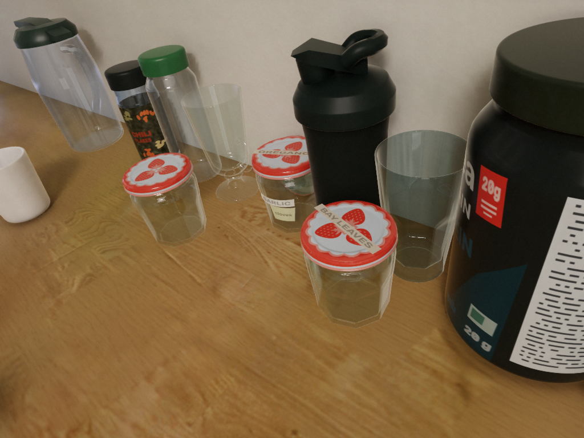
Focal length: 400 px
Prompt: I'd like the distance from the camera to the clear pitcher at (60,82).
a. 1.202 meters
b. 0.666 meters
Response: b. 0.666 meters

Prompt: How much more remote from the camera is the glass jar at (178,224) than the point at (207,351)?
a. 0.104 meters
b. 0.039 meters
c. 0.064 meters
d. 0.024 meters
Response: a. 0.104 meters

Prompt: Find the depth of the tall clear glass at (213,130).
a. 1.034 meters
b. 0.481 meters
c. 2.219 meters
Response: b. 0.481 meters

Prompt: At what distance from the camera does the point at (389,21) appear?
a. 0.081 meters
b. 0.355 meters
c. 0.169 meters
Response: b. 0.355 meters

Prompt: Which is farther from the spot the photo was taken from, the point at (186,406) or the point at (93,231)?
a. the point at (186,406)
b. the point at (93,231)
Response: b. the point at (93,231)

